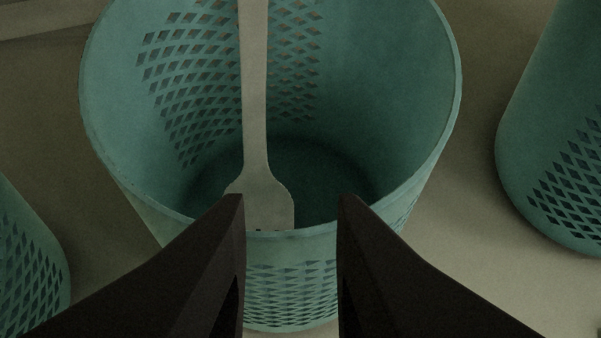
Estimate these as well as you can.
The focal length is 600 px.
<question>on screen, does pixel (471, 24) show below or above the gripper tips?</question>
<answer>above</answer>
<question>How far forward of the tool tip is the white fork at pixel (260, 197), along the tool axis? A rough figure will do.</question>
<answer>9 centimeters</answer>
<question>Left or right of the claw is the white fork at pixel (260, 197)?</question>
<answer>left</answer>
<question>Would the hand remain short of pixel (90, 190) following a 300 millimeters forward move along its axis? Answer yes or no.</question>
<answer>no</answer>
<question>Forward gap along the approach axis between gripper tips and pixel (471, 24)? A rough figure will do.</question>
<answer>20 centimeters</answer>
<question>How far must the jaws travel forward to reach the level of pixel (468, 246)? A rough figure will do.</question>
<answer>10 centimeters</answer>
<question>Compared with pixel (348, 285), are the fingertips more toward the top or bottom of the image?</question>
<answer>top</answer>
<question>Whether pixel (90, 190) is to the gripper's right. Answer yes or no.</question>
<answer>no</answer>
